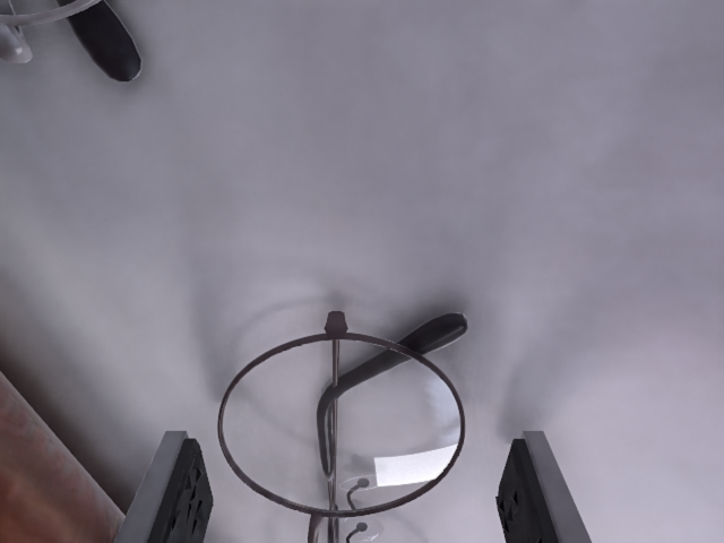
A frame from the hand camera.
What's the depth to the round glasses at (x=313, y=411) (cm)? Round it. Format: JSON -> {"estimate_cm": 10}
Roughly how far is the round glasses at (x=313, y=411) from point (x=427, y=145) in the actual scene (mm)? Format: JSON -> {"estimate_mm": 57}
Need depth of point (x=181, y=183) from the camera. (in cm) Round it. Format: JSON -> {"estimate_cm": 9}
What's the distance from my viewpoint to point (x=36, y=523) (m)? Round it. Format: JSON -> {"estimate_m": 0.10}
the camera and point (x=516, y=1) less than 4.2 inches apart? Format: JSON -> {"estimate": true}
